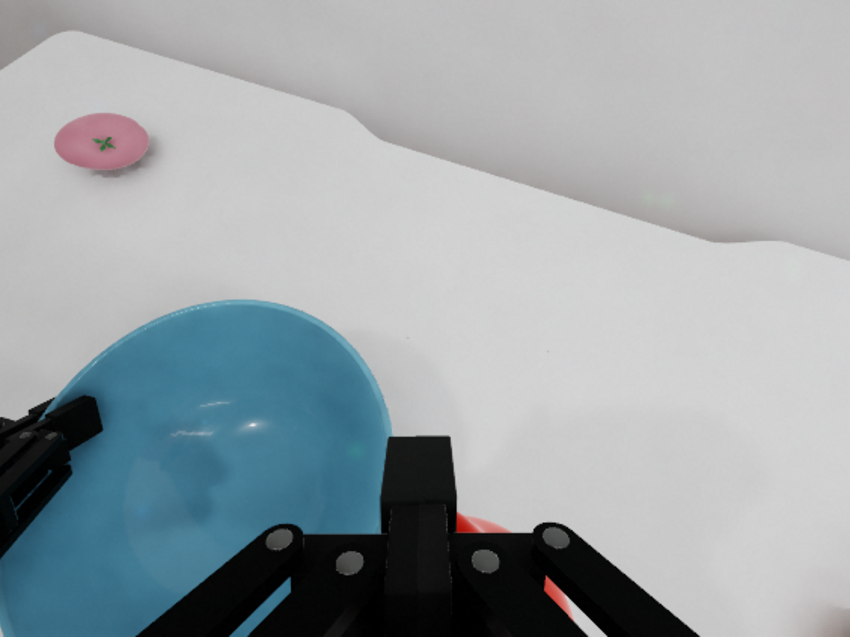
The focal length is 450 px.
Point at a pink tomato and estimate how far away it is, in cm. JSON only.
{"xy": [95, 137], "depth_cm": 38.7}
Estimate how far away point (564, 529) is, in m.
0.061
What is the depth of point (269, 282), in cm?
35.8
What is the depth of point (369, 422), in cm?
21.0
